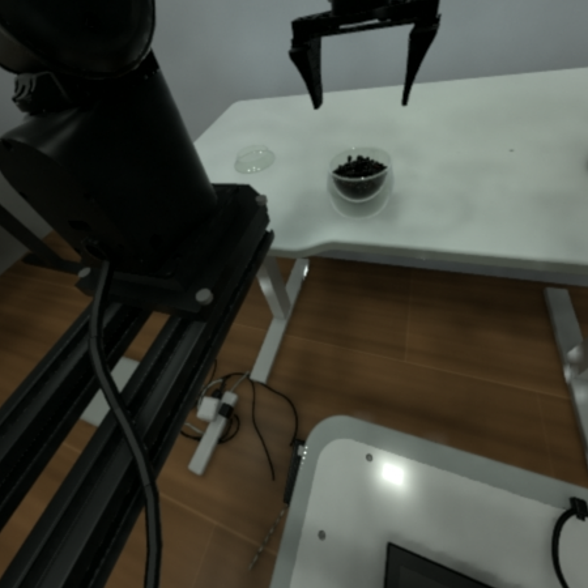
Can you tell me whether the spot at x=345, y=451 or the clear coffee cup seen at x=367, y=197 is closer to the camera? clear coffee cup seen at x=367, y=197
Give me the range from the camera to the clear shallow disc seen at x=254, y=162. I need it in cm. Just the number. 54.9
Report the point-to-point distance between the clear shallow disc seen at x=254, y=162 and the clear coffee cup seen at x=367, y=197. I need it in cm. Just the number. 28.0
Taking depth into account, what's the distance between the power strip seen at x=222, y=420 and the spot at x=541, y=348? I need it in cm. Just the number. 108.5
